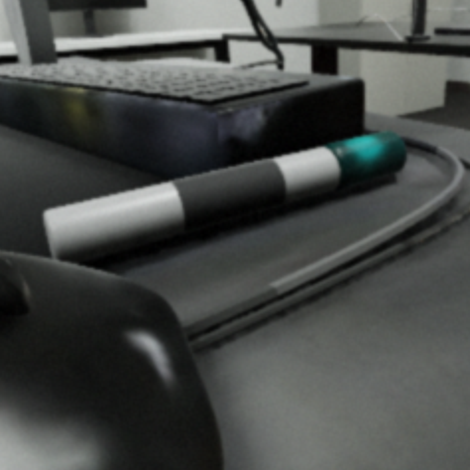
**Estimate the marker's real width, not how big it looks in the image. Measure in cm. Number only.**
1.6

